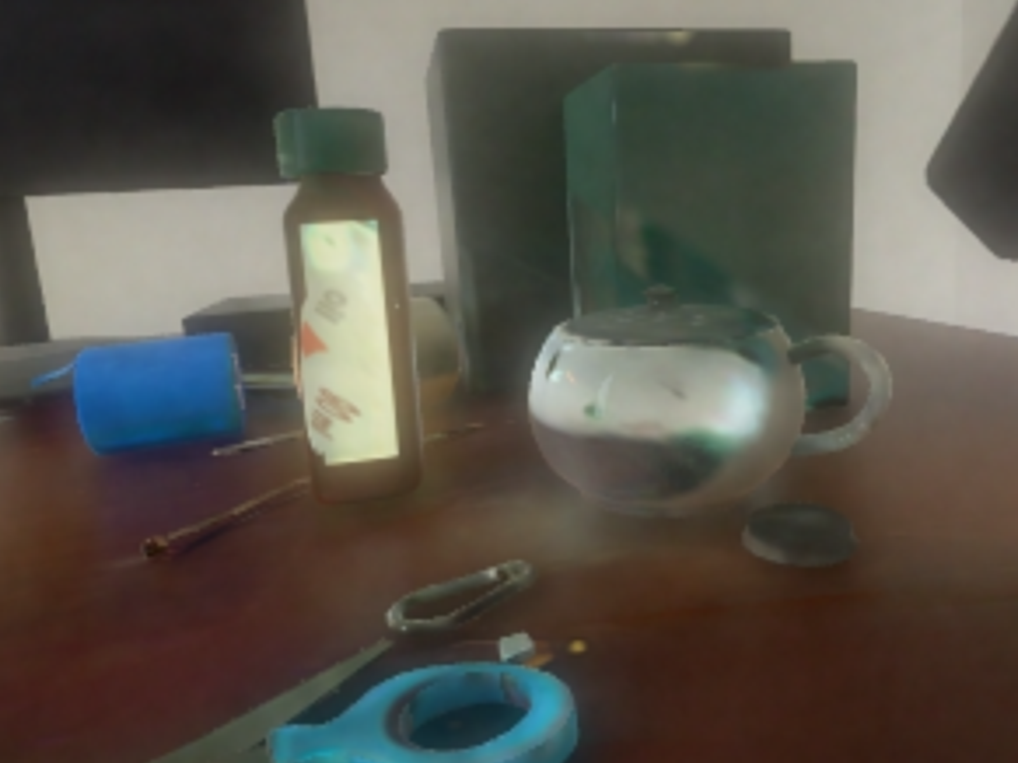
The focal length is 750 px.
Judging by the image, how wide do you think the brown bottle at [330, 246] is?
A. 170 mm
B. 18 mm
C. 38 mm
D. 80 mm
C

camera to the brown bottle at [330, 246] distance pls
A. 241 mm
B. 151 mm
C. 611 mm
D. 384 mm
A

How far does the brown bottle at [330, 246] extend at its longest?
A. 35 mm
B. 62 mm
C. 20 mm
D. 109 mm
D

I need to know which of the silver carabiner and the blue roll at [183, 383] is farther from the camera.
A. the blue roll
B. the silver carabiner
A

